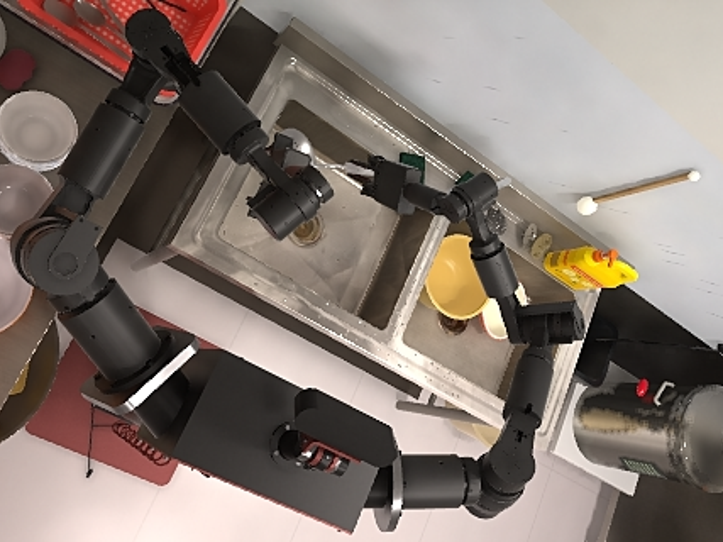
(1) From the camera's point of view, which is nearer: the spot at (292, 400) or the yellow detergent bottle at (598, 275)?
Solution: the spot at (292, 400)
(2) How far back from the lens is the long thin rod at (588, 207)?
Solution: 1.82 metres
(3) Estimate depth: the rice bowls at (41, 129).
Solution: 1.13 metres
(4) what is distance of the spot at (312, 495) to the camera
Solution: 1.07 metres
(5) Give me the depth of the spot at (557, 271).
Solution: 2.02 metres
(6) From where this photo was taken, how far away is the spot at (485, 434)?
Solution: 2.66 metres
